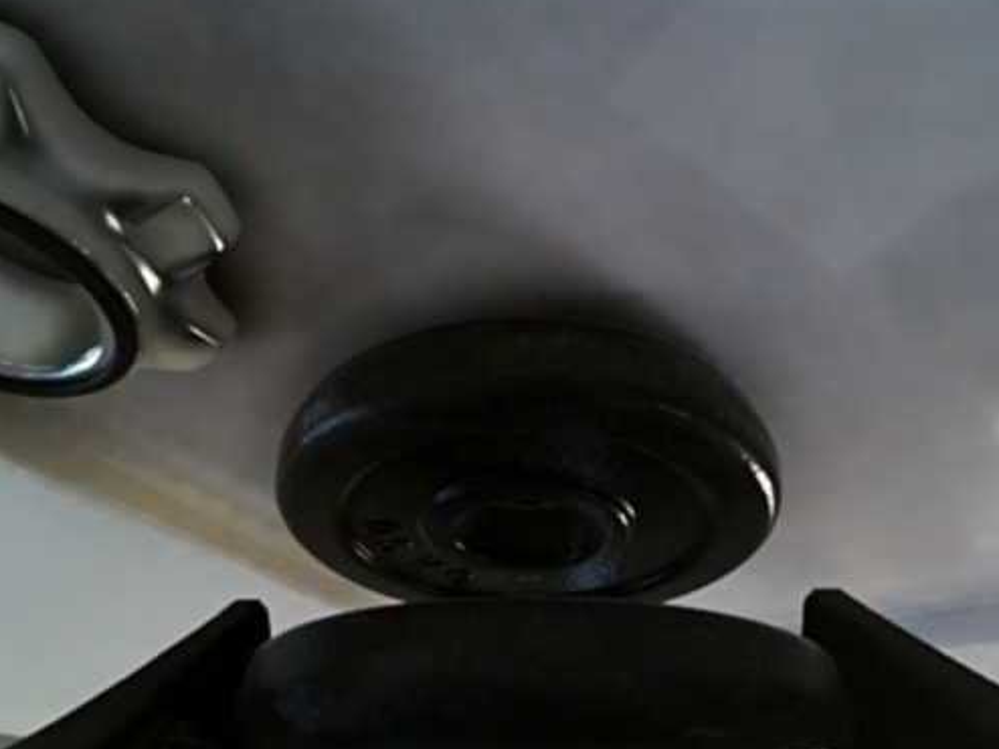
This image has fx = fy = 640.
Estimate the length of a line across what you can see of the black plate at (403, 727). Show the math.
Actual size ≈ 7.6 cm
Opposite edges: (234, 700), (851, 700)
Size in the image = 851 - 234 = 617 px
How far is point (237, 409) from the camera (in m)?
0.12
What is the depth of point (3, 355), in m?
0.08
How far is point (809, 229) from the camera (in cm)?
8.3
